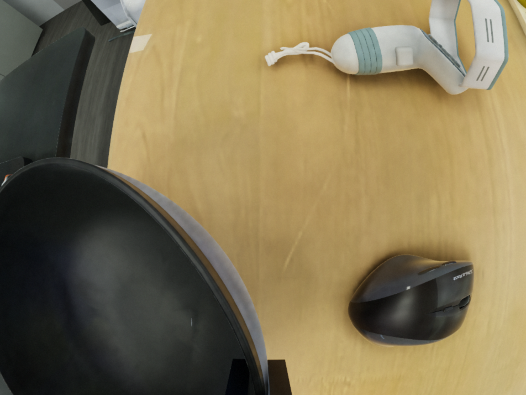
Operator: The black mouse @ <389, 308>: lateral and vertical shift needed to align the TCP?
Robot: 8.2cm right and 0.7cm up
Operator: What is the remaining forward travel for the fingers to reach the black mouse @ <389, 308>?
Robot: 5.4cm
